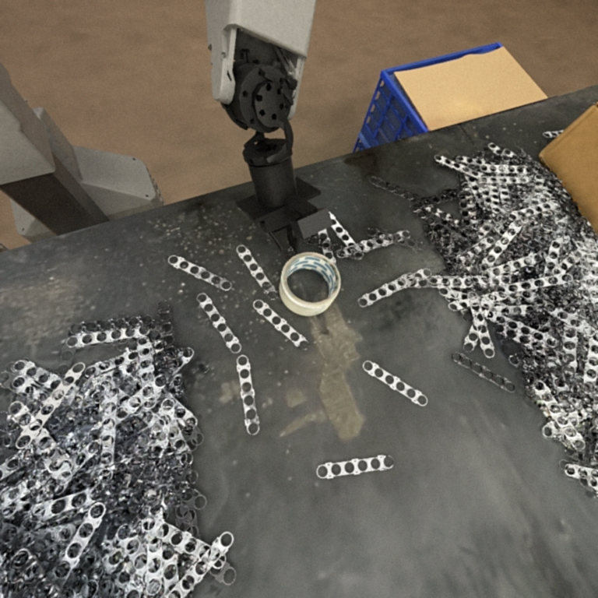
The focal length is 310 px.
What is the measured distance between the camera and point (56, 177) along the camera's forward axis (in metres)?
0.775

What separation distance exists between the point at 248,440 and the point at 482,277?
49.2 centimetres

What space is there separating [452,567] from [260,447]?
0.310 metres

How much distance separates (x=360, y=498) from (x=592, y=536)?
1.163ft

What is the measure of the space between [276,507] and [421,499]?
209 millimetres

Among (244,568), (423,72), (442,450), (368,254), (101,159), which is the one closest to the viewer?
(244,568)

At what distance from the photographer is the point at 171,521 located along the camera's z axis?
40.5 cm

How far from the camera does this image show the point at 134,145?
1.670m

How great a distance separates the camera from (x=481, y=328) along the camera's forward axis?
52.9 cm

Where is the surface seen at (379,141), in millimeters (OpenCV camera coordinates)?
(368, -721, 1410)

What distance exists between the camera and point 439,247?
57.2 centimetres

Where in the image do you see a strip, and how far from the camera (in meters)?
(37,439), 0.386 meters

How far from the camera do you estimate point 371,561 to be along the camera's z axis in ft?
1.364

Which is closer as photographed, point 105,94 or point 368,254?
point 368,254

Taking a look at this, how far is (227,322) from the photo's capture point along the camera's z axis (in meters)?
0.496

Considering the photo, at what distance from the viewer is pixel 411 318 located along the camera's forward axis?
535 millimetres

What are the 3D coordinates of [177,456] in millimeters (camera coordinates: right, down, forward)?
(-163, 211, 412)

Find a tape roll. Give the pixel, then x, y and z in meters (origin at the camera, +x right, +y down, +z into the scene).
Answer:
[309,260], at (0.017, -0.063, 0.507)

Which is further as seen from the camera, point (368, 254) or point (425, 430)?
point (368, 254)
